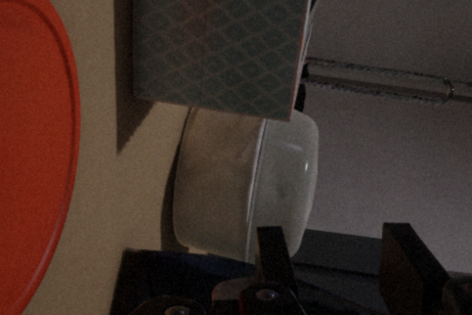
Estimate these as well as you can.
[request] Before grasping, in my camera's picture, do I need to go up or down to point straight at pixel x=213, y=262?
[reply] down
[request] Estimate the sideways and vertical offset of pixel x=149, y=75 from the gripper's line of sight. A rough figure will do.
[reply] left: 8 centimetres, then up: 1 centimetre
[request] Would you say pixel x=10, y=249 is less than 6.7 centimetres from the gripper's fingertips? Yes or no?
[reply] no
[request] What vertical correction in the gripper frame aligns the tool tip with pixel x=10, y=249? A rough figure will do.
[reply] down: 4 centimetres
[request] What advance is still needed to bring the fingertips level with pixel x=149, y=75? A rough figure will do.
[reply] 28 centimetres
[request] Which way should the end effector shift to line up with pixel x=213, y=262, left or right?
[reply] left
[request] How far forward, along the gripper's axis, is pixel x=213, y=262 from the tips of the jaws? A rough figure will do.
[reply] 29 centimetres
